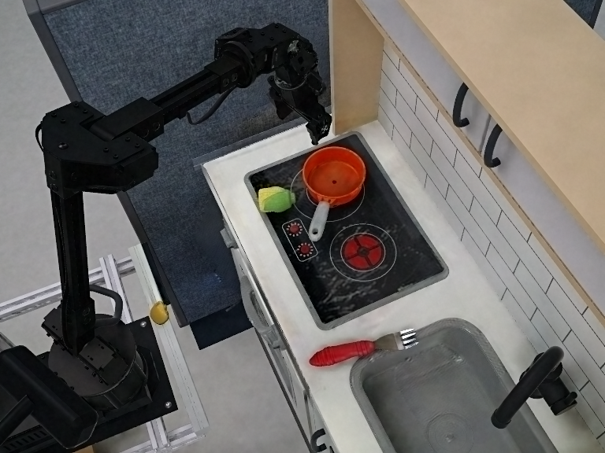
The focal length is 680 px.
depth reading for the kitchen utensil @ <321, 358>: 84.1 cm
depth reading for the tap lever @ <570, 399>: 74.1 cm
depth reading for the pan @ <318, 174>: 100.2 cm
depth reading for pixel <137, 358>: 81.6 cm
